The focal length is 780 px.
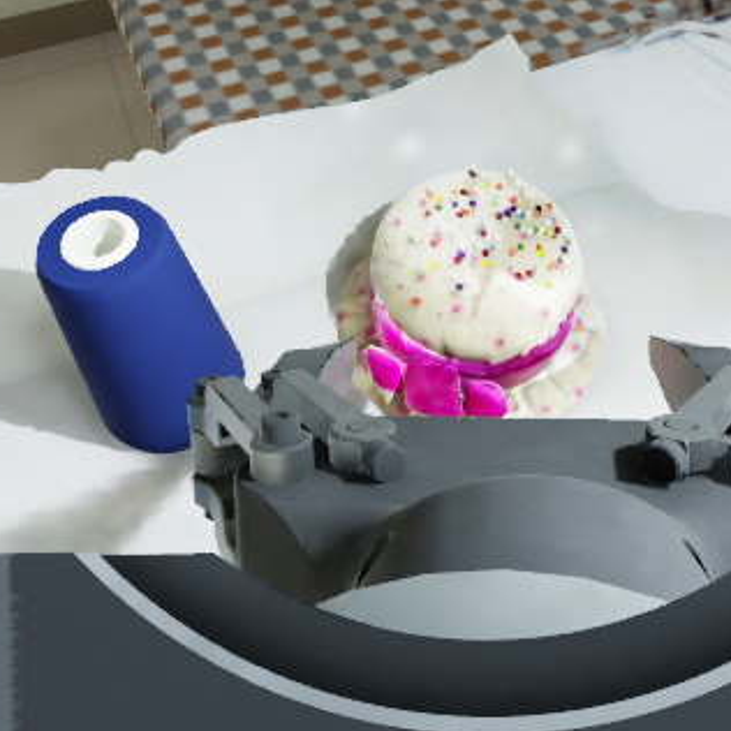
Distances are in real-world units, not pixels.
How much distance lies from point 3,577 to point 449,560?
7.3 cm

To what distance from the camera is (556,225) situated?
1.025 feet

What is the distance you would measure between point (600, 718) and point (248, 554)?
0.12m

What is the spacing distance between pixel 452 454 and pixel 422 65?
45.5 cm

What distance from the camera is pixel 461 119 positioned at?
0.41 metres

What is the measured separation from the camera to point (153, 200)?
1.259ft

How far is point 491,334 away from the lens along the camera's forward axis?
0.29 meters

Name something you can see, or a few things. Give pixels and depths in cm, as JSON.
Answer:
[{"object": "navy thread cone", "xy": [139, 368], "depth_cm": 28.9}]

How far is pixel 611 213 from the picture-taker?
40.4 cm

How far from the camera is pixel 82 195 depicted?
0.38m

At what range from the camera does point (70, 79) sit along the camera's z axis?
1714mm

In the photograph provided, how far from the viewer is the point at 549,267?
29.7 cm

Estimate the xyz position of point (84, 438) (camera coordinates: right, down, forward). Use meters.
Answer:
(-0.112, 0.024, 0.347)

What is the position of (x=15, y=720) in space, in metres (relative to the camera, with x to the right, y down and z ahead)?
(-0.007, 0.007, 0.018)
